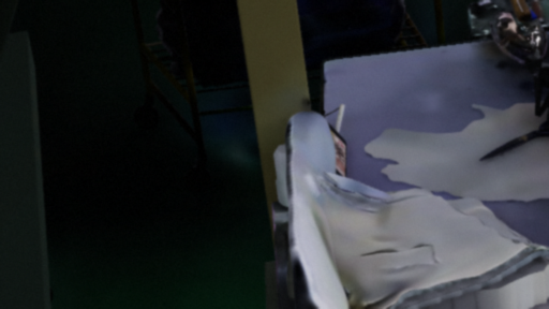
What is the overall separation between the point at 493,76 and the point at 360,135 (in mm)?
341

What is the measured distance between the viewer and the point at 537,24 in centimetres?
461.2

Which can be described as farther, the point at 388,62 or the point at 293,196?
the point at 388,62

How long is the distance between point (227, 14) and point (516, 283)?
2078 millimetres

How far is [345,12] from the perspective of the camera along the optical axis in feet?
18.439

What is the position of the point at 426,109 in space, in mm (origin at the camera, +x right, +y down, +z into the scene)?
(312, -91, 4434)

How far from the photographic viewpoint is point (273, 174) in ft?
13.774

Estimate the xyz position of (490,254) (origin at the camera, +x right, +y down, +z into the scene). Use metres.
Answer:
(0.376, 0.174, 3.754)

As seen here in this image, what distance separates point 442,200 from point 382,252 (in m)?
0.245

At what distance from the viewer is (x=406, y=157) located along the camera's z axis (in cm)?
427.5

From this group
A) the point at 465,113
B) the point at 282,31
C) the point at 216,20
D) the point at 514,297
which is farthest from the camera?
the point at 216,20

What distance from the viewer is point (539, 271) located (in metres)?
3.753

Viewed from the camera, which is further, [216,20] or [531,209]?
[216,20]

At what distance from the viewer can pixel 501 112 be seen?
438.1 cm

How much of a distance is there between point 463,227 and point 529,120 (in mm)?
549

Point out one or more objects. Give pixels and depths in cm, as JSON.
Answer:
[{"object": "white sleeve board", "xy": [308, 167], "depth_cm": 392.6}, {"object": "fabric panel", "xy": [412, 249], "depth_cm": 379.4}]

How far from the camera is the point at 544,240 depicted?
13.009 feet

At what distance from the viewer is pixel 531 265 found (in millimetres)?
3774
